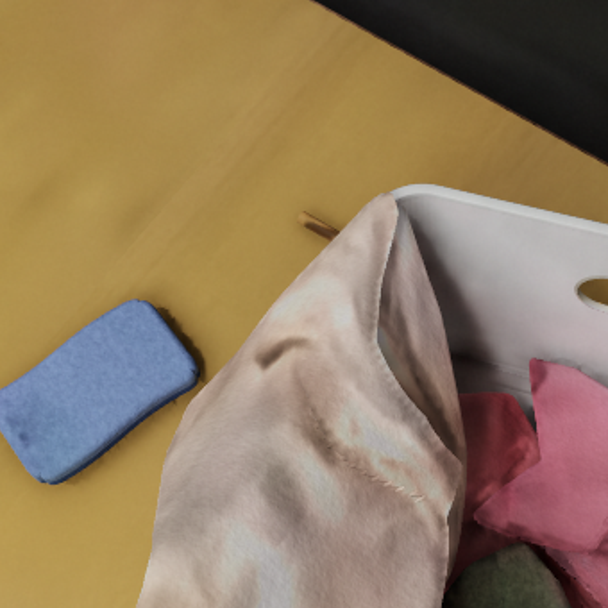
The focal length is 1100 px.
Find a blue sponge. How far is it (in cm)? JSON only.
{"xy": [54, 408], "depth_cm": 61.1}
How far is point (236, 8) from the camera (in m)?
0.719
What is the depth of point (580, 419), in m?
0.562
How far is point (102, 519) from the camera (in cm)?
60.6
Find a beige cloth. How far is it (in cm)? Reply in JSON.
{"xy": [371, 496], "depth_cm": 43.1}
